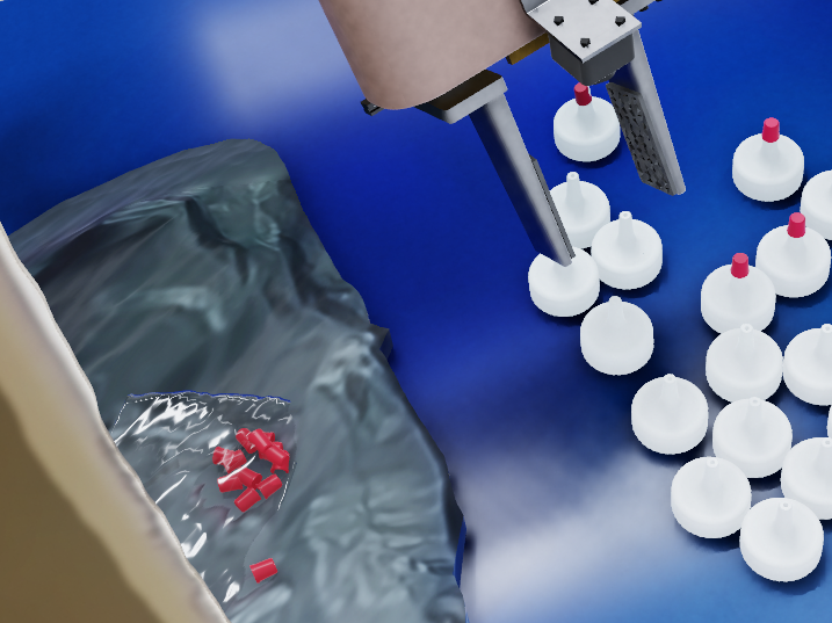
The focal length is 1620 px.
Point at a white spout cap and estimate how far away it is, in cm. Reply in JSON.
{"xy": [628, 340], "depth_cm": 74.1}
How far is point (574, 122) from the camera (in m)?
0.82
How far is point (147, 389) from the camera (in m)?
0.76
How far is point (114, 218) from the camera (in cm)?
81.3
